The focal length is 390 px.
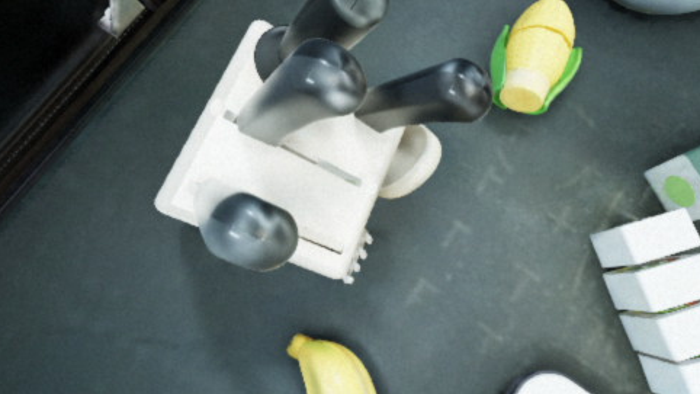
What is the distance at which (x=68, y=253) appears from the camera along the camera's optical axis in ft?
0.88

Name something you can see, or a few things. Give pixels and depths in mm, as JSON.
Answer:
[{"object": "white rectangular block", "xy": [644, 294], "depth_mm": 181}, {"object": "toy knife", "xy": [391, 103], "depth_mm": 115}]

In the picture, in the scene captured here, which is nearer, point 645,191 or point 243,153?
point 243,153

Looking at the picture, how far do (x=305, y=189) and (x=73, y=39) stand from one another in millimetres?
234

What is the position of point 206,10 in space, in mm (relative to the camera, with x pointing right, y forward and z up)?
(-104, 296, 137)

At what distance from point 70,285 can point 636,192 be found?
35.9 cm

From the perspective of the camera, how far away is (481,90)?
0.310ft

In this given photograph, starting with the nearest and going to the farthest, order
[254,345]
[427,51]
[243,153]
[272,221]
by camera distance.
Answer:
[272,221] → [243,153] → [254,345] → [427,51]

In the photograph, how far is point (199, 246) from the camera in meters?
0.26

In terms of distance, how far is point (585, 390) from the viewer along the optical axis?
0.18m

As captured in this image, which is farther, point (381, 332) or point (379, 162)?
point (381, 332)

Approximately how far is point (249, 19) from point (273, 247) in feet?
0.86

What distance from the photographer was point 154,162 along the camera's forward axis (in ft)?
0.90

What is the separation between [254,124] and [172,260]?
0.18 m

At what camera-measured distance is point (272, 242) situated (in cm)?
7.5

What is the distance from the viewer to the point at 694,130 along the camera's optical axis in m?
0.23

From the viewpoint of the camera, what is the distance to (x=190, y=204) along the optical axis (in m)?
0.12

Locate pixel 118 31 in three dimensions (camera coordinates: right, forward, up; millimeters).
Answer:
(-151, 272, 109)
